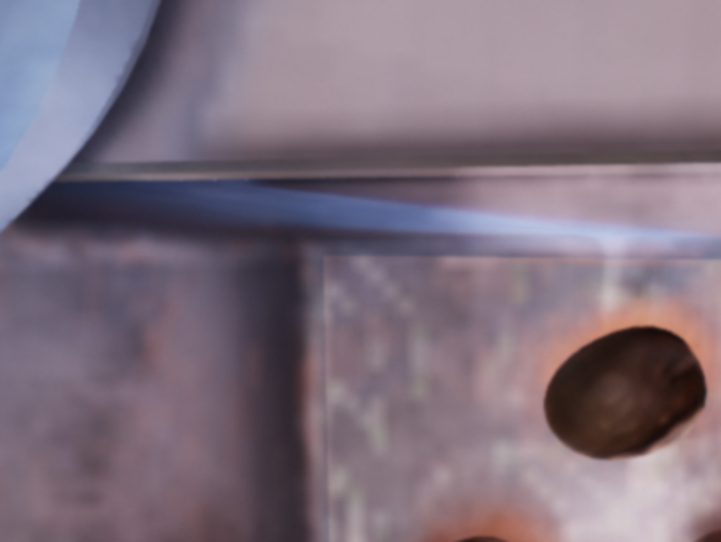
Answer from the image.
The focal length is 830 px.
Tell me how far into the scene the surface at 40,68 sits, measured from the camera. (Unit: cm) A rough figure will do.
=> 8
how far between the surface at 296,482 and the surface at 40,68
(Unit: cm) A rough figure will do.
=> 24
Report the depth value at the surface at 215,428. (Unit: cm) A rough figure will do.
=> 26
What's the distance from my viewpoint to the surface at 20,81? (Unit: cm) A rough figure will do.
=> 8
So how far away from us is the surface at 29,326 in this picture? (Unit: cm) A rough figure will do.
=> 19
